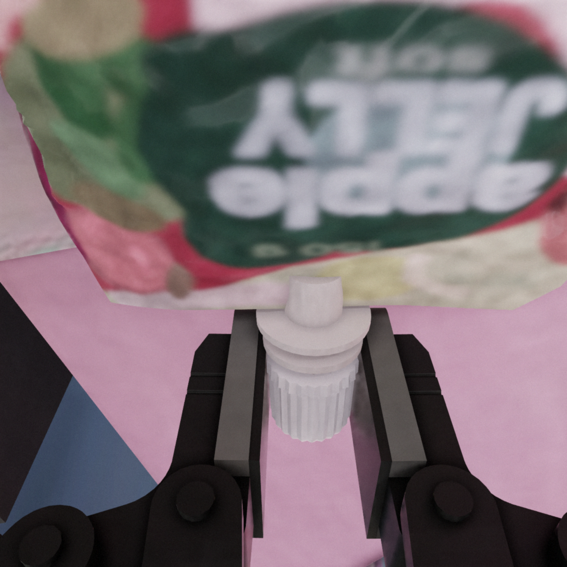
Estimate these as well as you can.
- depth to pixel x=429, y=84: 58 millimetres
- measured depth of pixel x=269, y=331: 88 millimetres
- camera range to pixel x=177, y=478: 73 millimetres
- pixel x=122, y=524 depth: 73 millimetres
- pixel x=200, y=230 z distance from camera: 72 millimetres
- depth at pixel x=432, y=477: 73 millimetres
